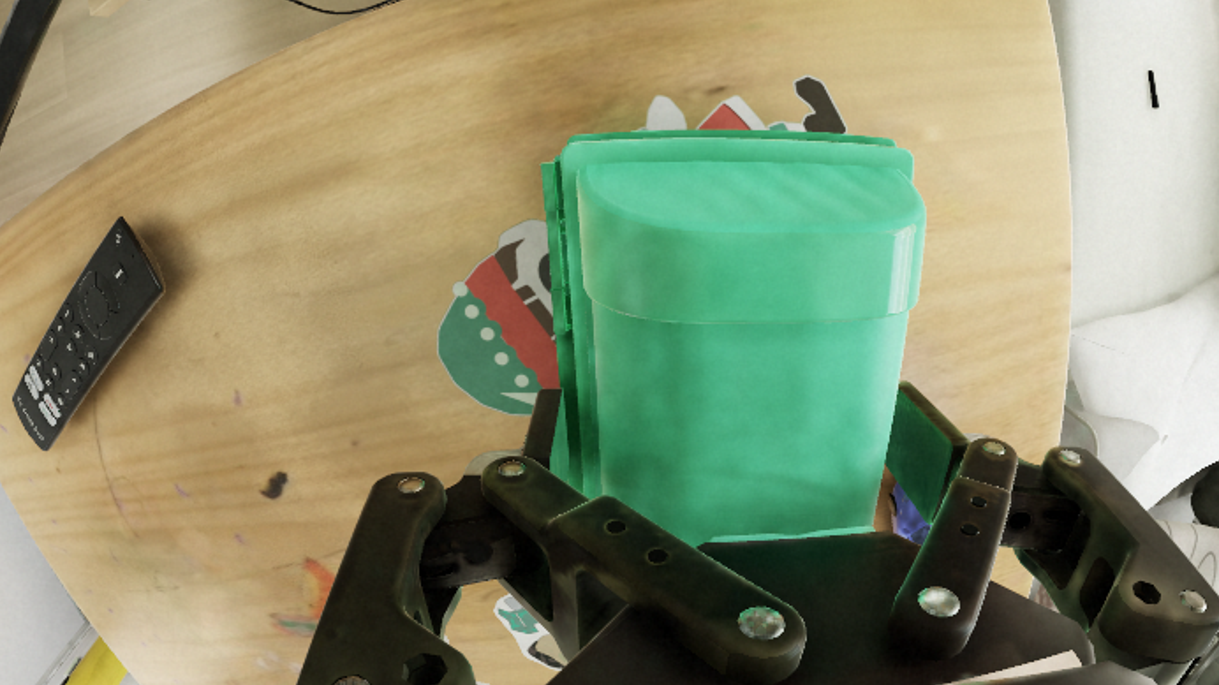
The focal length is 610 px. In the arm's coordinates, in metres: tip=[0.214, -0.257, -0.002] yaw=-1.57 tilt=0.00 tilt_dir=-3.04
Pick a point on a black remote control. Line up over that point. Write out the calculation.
Black remote control: at (94, 314)
Where the gripper would land: (704, 340)
Offset right in the image ≈ -0.247 m
Offset up in the image ≈ 0.022 m
Image right, in the arm's axes = (cos(yaw), sin(yaw)) = (cos(-1.57), sin(-1.57)) = (0.001, -1.000)
Image up, in the arm's axes = (-sin(yaw), cos(yaw)) = (1.000, 0.001)
Move = offset right × image right + offset up × image up = -0.247 × (0.001, -1.000) + 0.022 × (1.000, 0.001) = (0.022, 0.247) m
New position = tip + move = (0.214, -0.257) + (0.022, 0.247) = (0.236, -0.010) m
Distance to move = √(0.022² + 0.247²) = 0.248 m
Lined up already (within 0.02 m)? 0.248 ≥ 0.02, so no
